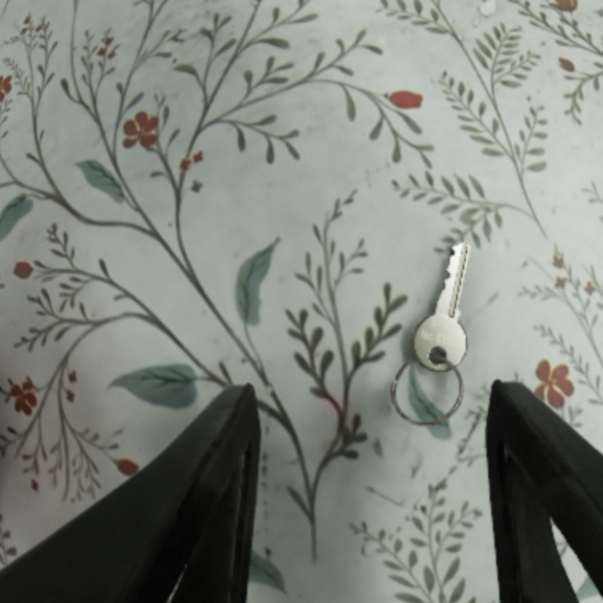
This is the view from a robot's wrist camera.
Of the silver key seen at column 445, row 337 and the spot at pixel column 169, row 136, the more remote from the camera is the spot at pixel column 169, row 136.
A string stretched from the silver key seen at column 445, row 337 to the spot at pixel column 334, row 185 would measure 58mm.
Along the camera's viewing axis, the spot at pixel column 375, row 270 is 149mm out.
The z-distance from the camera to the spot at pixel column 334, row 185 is 154mm.
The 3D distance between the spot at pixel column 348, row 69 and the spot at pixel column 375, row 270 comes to 71mm.
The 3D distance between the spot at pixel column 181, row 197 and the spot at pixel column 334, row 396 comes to 83mm.
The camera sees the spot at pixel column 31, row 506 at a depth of 162mm.
